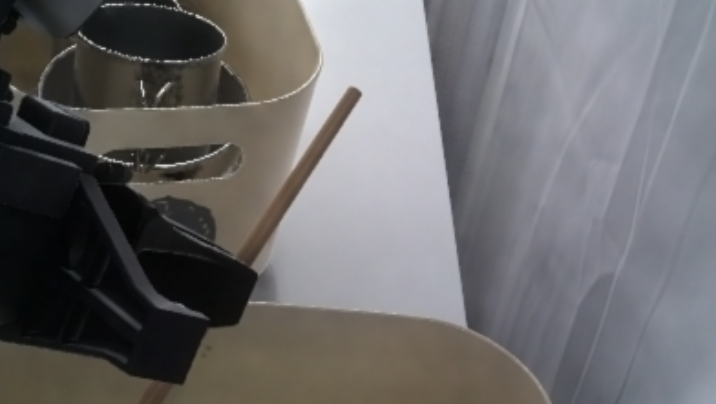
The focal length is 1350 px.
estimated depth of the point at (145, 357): 36 centimetres.
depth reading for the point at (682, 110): 67 centimetres.
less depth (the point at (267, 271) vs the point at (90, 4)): The point at (90, 4).
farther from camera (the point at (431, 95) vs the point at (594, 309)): The point at (431, 95).
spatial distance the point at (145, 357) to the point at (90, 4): 11 centimetres.
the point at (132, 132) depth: 66 centimetres.
